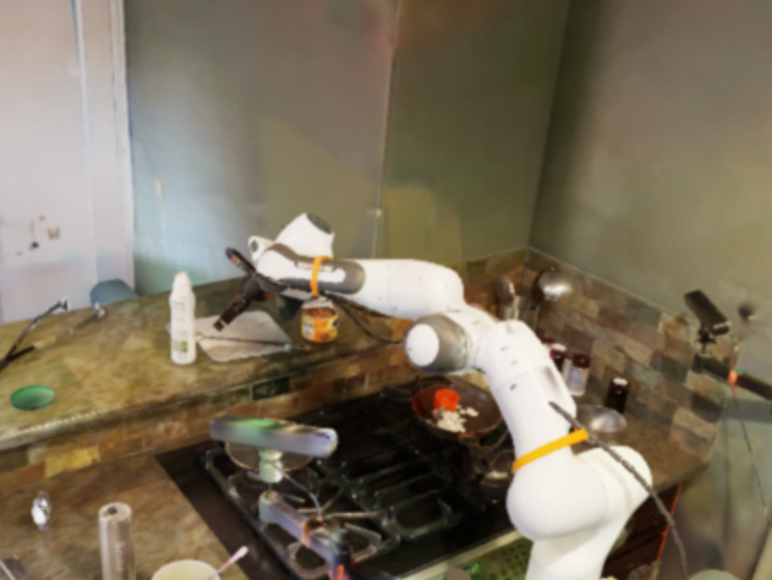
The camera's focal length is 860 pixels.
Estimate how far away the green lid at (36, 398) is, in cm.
168.0
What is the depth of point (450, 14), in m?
1.859
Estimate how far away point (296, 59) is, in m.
2.139
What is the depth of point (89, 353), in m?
1.888
